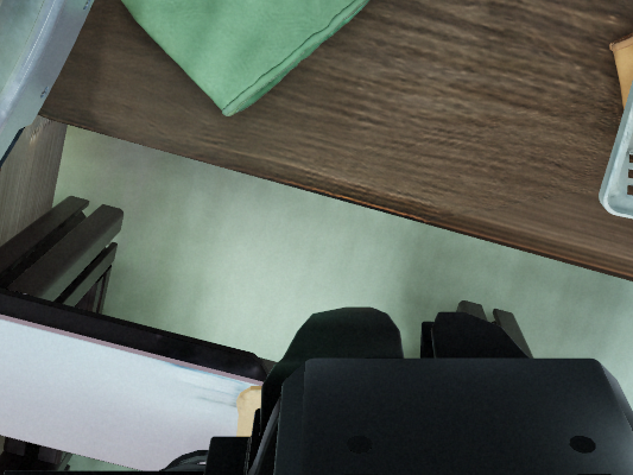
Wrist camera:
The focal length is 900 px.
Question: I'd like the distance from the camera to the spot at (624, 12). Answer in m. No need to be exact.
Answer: 0.43

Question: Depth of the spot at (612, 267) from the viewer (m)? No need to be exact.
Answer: 0.47

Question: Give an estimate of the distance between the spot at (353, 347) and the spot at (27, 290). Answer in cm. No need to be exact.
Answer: 36

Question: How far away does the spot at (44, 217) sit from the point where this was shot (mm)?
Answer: 549

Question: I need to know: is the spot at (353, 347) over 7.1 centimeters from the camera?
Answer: yep

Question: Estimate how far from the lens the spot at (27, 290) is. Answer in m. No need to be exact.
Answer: 0.44

